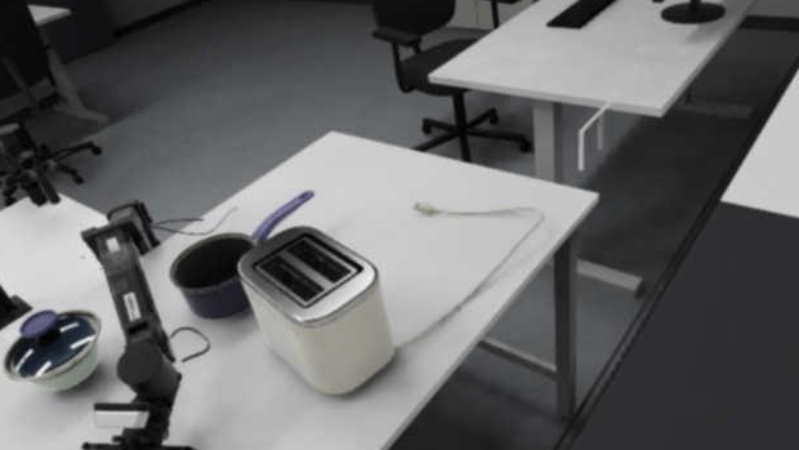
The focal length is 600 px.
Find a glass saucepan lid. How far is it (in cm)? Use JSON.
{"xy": [35, 361], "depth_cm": 101.6}
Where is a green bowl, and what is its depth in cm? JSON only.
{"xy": [62, 381], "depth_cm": 103.8}
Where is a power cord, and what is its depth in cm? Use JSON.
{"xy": [422, 206], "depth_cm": 133.3}
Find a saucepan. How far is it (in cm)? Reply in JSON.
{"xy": [210, 259], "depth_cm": 125.2}
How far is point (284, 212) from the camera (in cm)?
126.1
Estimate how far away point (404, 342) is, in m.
1.04
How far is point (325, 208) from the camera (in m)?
1.42
